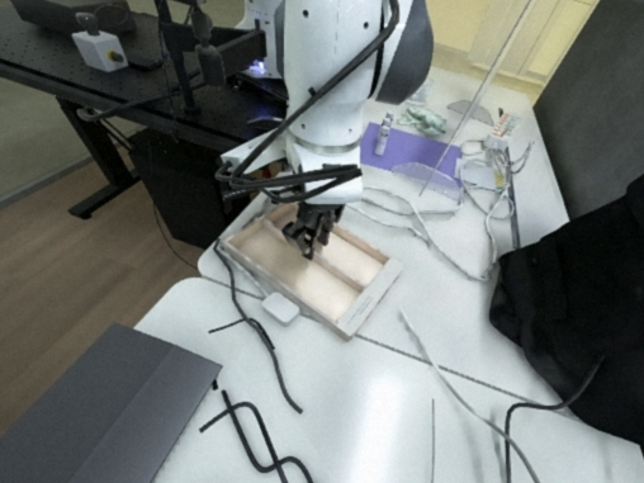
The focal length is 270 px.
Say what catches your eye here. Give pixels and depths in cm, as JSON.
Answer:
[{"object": "clear board", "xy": [421, 171], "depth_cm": 67.9}, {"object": "dark grey slab", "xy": [109, 401], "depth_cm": 29.6}, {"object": "green patterned cloth", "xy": [416, 115], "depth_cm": 93.8}]

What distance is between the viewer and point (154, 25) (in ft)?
3.983

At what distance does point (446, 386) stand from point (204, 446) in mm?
333

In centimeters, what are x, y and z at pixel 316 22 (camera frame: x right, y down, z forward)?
(0.1, -16.6, 22.5)

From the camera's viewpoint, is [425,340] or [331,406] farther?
[425,340]

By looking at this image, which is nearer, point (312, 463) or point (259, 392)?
point (312, 463)

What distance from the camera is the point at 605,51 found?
88.0cm

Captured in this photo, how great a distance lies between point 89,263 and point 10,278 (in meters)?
0.259

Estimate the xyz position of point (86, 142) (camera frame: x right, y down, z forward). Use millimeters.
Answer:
(-1065, -436, 1442)

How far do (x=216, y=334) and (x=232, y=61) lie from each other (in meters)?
0.550

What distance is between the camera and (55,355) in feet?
3.454

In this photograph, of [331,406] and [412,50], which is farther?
[331,406]

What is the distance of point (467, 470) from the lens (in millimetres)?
291

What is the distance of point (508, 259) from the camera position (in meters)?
0.494

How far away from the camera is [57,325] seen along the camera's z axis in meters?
1.132

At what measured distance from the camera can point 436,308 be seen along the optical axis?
45.1 centimetres

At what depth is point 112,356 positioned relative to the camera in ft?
1.078

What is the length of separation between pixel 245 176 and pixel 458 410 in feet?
2.204
